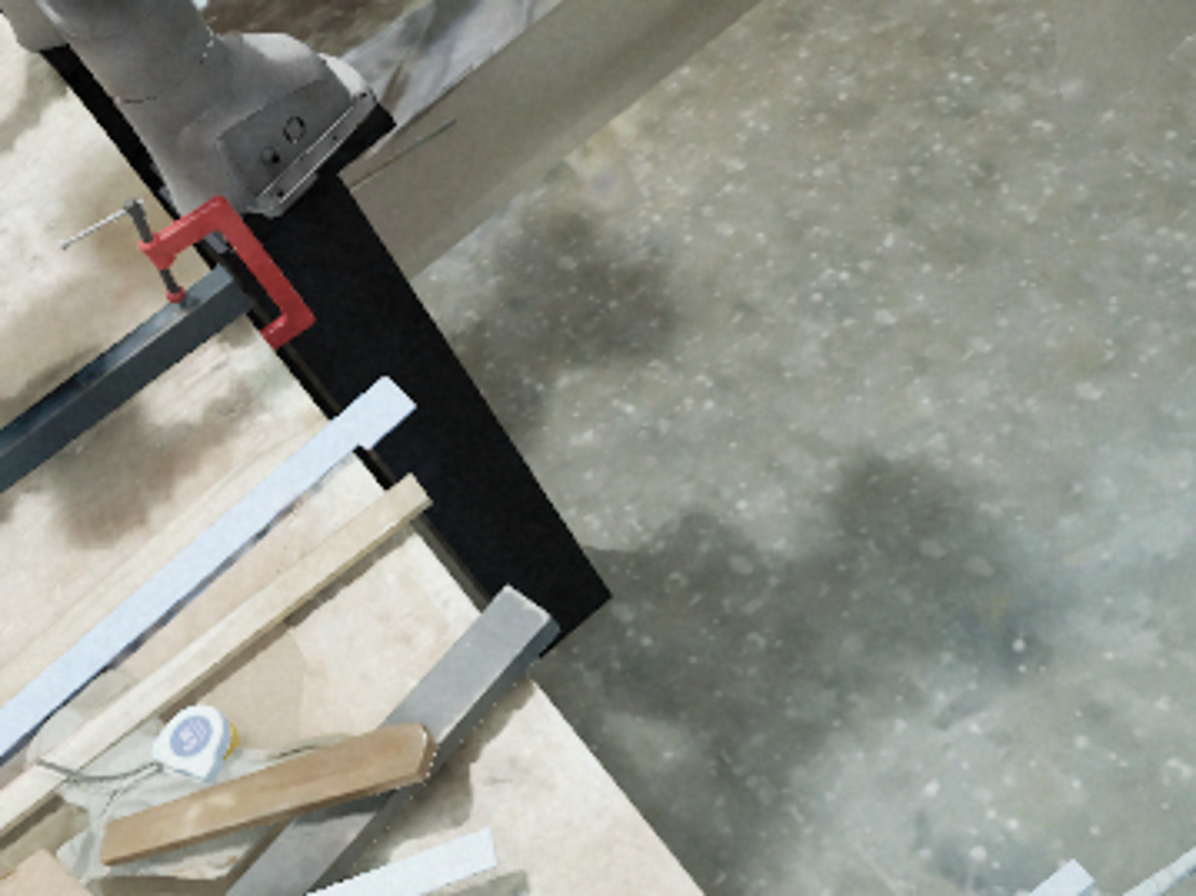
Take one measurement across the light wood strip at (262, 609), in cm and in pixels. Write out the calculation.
Real size ≈ 35.7 cm
Endpoints: (62, 765), (422, 487)
Size in pixels = √((422 − 62)² + (765 − 487)²) = 455 px
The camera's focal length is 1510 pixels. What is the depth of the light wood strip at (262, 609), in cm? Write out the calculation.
Distance from the camera = focal length × real size ÷ size in pixels = 1510 × 35.7 ÷ 455 = 118.5 cm
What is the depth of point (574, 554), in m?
2.086
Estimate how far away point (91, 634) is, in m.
1.256
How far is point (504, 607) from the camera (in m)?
1.127
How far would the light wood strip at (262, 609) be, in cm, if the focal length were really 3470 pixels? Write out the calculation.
Distance from the camera = focal length × real size ÷ size in pixels = 3470 × 35.7 ÷ 455 = 272.3 cm
